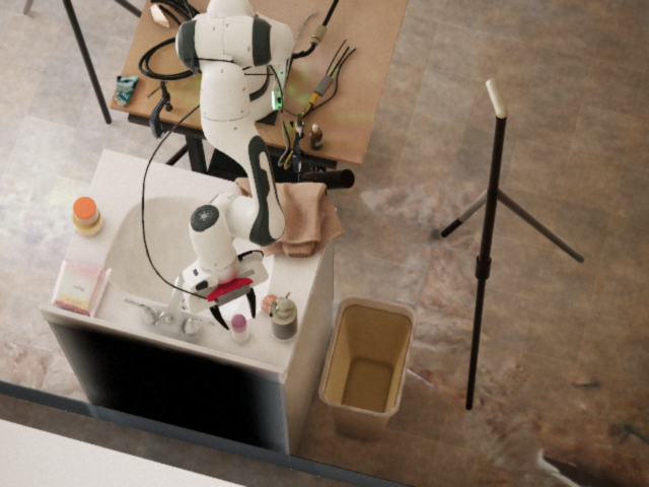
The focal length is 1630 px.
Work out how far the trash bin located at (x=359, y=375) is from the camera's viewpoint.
4.81m

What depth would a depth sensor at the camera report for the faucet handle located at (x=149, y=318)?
3.90m

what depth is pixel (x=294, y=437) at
4.56m

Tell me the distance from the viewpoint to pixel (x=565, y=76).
5.17m

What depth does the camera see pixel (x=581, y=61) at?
5.19m

